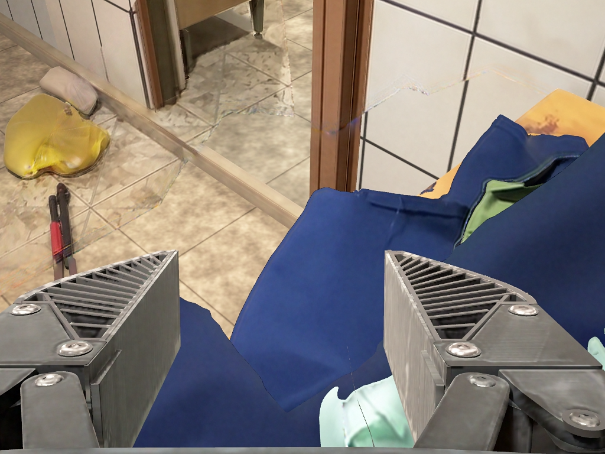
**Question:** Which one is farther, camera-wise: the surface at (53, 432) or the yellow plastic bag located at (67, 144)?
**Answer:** the yellow plastic bag located at (67, 144)

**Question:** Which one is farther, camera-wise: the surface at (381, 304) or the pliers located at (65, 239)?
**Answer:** the pliers located at (65, 239)

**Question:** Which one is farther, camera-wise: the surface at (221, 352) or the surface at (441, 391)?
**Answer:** the surface at (221, 352)

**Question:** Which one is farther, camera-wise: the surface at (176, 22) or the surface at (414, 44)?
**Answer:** the surface at (176, 22)

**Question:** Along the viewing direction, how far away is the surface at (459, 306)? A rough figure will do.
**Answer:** 0.13 meters

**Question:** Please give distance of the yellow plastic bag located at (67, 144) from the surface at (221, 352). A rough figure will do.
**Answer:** 1.74 meters

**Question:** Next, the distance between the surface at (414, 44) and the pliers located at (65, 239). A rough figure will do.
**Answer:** 1.04 meters

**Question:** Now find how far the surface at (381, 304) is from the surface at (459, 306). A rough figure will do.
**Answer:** 0.33 meters

